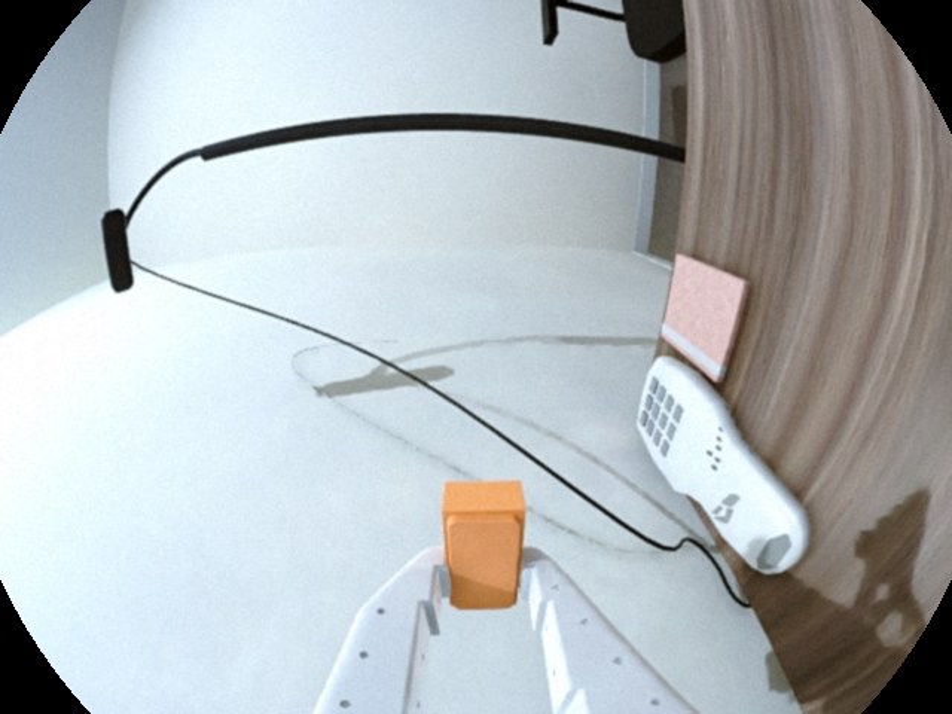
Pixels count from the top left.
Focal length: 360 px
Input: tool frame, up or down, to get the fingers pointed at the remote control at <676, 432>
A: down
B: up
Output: A
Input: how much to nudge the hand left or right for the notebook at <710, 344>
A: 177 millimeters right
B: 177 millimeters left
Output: A
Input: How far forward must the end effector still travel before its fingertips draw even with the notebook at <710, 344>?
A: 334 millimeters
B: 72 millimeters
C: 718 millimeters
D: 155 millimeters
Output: D
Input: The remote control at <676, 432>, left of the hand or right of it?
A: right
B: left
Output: A
